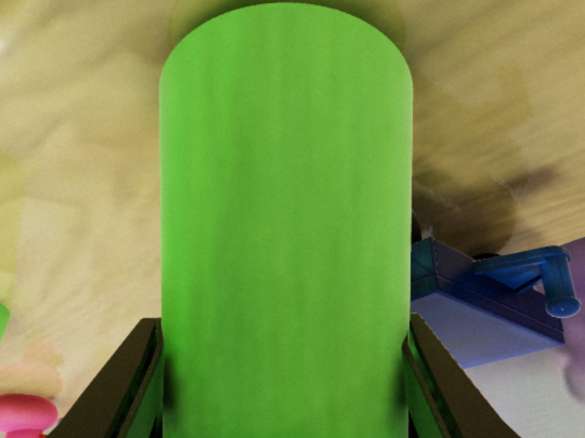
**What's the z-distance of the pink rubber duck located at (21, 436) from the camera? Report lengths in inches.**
about 17.1 inches

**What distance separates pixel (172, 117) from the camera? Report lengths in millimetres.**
about 123 millimetres

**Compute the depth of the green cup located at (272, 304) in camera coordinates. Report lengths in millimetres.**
about 95 millimetres

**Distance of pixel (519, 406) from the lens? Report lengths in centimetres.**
about 23.6 centimetres

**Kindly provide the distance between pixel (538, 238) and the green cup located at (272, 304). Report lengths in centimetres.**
about 16.5 centimetres

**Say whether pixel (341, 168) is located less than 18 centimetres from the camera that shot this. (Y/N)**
Y

